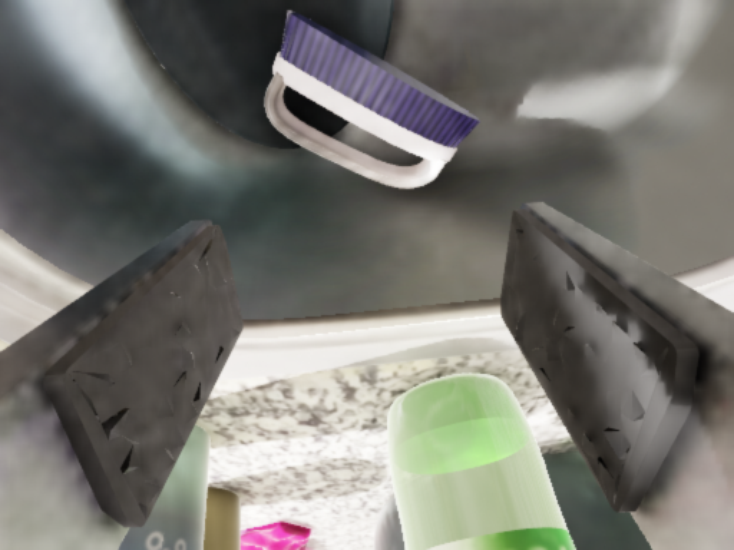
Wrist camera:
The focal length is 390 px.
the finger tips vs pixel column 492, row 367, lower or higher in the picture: higher
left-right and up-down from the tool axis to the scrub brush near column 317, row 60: 27 millimetres to the left and 46 millimetres up
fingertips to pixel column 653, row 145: 270 millimetres
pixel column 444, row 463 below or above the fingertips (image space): below
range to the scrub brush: 212 millimetres
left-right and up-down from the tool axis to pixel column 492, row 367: 76 millimetres to the right and 119 millimetres down
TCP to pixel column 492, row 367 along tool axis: 112 millimetres
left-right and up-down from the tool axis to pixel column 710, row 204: 192 millimetres to the right and 26 millimetres down
